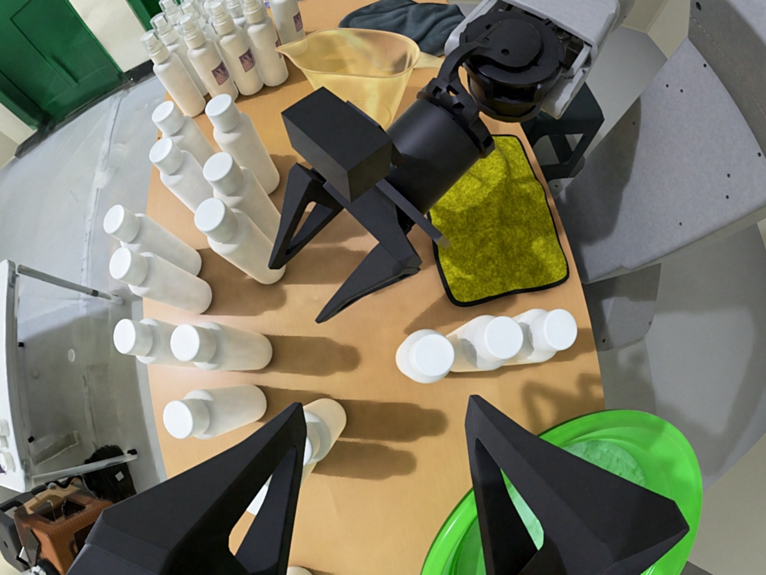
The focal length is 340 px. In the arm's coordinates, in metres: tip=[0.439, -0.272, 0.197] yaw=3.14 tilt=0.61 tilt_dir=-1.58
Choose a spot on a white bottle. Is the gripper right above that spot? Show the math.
White bottle: pixel (243, 253)
Where the gripper would land: (385, 380)
Offset right in the image: about -0.109 m
Offset up in the image: about 0.098 m
Image right, in the arm's axes = (cos(yaw), sin(yaw)) = (cos(3.14), sin(3.14)) = (-1.000, 0.002)
Image up, in the arm's axes = (-sin(yaw), cos(yaw)) = (-0.002, -1.000)
Move = offset right * image right + offset up * image up = -0.109 * (-1.000, 0.002) + 0.098 * (-0.002, -1.000) = (0.109, -0.098) m
New position = tip + move = (0.439, -0.272) + (0.109, -0.098) = (0.548, -0.370) m
Length of the move = sqrt(0.109^2 + (-0.098)^2) = 0.147 m
Lined up (within 0.02 m)? 0.147 >= 0.02, so no
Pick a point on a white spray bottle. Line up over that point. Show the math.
White spray bottle: pixel (169, 64)
Where the gripper would land: (385, 380)
Offset right in the image: about -0.259 m
Offset up in the image: about 0.348 m
Image right, in the arm's axes = (cos(yaw), sin(yaw)) = (cos(3.14), sin(3.14)) = (-1.000, 0.002)
Image up, in the arm's axes = (-sin(yaw), cos(yaw)) = (-0.002, -1.000)
Move = offset right * image right + offset up * image up = -0.259 * (-1.000, 0.002) + 0.348 * (-0.002, -1.000) = (0.258, -0.349) m
New position = tip + move = (0.439, -0.272) + (0.258, -0.349) = (0.697, -0.621) m
Length of the move = sqrt(0.258^2 + (-0.349)^2) = 0.434 m
Lined up already (within 0.02 m)? 0.434 >= 0.02, so no
